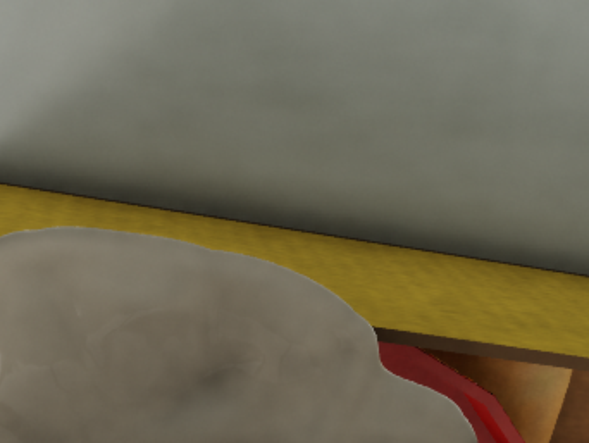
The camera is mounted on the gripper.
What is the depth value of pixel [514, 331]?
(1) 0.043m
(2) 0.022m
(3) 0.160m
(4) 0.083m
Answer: 3
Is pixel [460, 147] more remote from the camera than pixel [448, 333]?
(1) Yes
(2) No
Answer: 1
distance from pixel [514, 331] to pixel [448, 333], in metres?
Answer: 0.016m.
